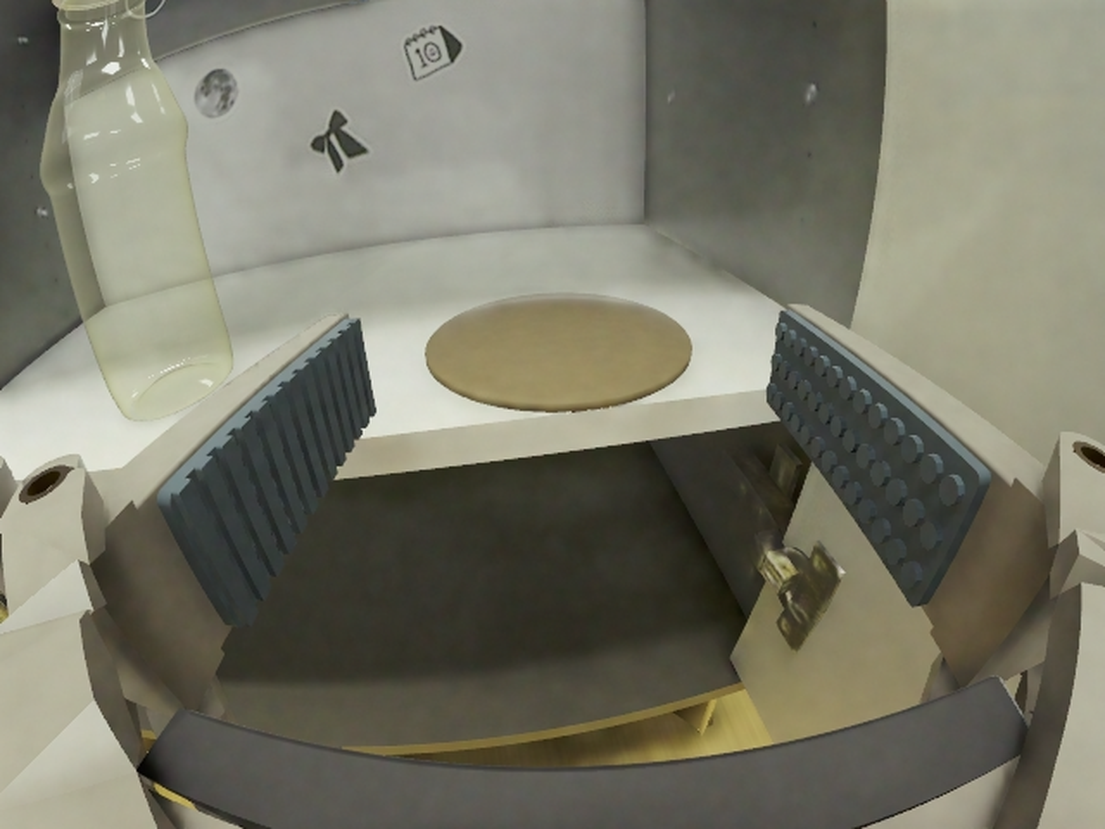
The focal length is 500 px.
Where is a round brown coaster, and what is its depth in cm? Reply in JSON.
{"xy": [508, 354], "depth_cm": 17.1}
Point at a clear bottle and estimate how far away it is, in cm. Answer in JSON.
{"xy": [175, 356], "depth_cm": 14.2}
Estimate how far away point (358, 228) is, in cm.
34.9
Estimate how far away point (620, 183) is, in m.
0.37
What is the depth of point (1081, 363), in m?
0.07
